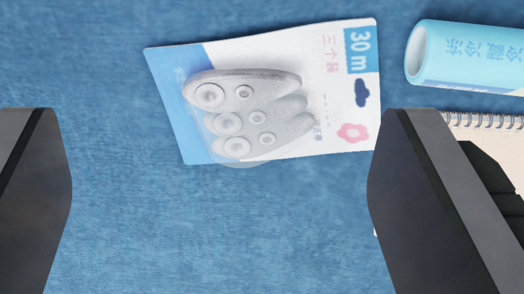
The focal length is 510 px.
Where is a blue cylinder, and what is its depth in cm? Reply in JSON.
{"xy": [483, 48], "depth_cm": 33.4}
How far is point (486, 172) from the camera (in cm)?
7.1
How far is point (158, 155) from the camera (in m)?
0.46
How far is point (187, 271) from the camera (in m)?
0.57
